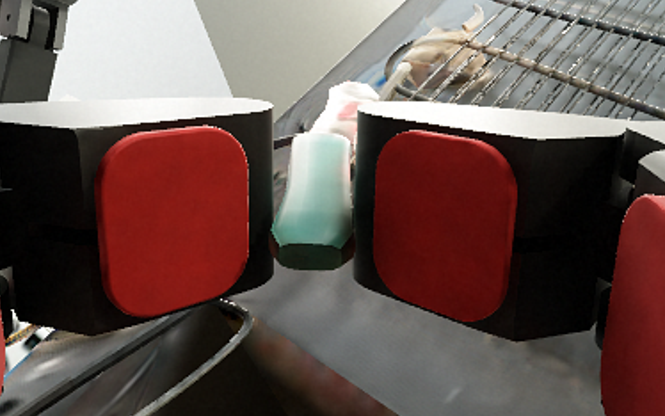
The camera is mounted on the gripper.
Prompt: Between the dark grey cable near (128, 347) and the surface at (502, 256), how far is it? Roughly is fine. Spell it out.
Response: twenty-two centimetres

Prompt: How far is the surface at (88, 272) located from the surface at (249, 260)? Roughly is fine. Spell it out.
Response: three centimetres

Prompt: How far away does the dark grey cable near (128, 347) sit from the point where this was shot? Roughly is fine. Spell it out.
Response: twenty-nine centimetres

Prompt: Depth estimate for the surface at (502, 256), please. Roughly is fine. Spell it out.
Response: eleven centimetres

